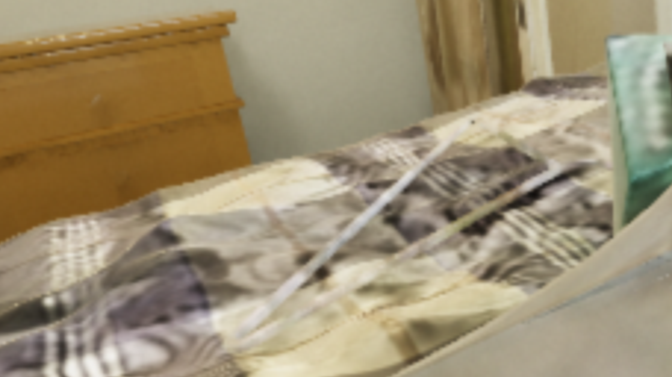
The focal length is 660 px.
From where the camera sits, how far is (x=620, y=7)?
1.54m

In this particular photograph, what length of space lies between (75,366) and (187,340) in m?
0.06

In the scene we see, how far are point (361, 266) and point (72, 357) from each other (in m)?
0.19

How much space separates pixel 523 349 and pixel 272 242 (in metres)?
0.34

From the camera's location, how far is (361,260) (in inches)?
20.22

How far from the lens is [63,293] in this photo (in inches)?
22.00

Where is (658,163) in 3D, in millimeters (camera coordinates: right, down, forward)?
(180, -14, 342)

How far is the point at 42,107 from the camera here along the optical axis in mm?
1992

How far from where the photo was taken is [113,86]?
2022 millimetres

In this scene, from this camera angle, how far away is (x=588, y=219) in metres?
0.50

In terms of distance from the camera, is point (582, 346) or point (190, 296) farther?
point (190, 296)

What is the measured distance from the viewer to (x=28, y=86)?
1.97 metres

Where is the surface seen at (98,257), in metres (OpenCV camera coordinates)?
(-0.192, 0.058, 0.642)

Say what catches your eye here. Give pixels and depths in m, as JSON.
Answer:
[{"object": "hanger", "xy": [316, 263], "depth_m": 0.511}]

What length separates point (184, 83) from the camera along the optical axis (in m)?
2.07

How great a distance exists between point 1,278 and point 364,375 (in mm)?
401
